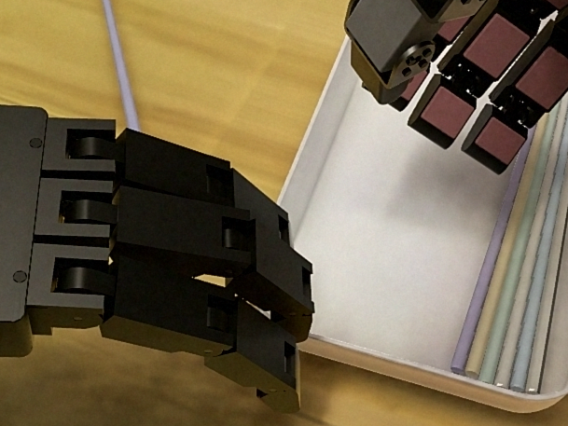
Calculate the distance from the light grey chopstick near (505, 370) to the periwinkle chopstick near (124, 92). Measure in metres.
0.318
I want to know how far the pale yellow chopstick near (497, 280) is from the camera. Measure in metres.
0.579
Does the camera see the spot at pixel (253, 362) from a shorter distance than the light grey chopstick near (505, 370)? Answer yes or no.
Yes.
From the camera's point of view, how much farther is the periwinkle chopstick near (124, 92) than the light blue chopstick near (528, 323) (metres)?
0.118
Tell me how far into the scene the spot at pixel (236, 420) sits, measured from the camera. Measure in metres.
0.557
